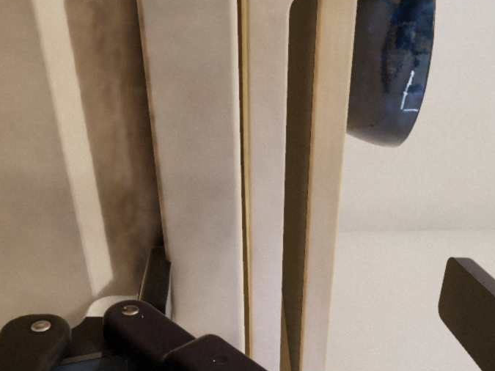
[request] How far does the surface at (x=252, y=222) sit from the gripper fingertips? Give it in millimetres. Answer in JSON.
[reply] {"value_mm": 128}
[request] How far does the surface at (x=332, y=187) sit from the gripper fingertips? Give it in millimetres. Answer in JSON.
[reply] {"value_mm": 150}
